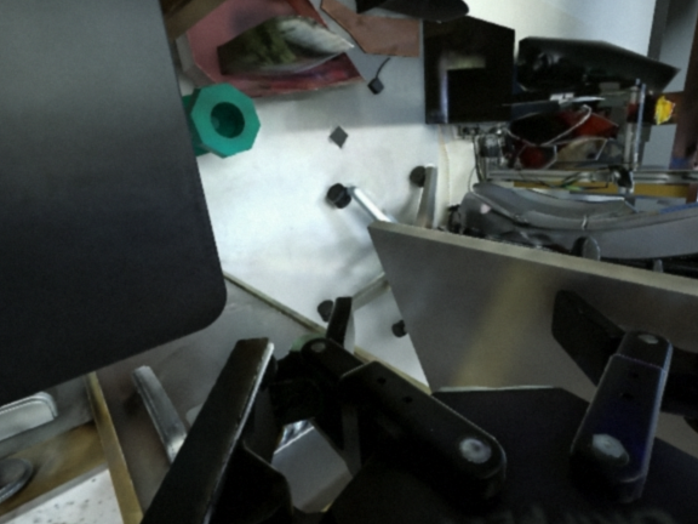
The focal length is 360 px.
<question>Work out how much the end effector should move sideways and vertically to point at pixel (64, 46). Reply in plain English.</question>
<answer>Move 17.0 cm left and 10.9 cm up to align with pixel (64, 46).</answer>
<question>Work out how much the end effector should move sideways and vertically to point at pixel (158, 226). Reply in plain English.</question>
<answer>Move 15.1 cm left and 2.6 cm up to align with pixel (158, 226).</answer>
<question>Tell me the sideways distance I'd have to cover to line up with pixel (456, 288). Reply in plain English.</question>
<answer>It's 1.2 cm right.</answer>
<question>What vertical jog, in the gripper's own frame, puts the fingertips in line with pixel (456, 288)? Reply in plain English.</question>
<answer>The TCP, moving up or down in the tool frame to center on pixel (456, 288), needs to go 1.1 cm down.</answer>
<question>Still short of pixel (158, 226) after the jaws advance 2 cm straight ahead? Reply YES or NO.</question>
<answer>YES</answer>
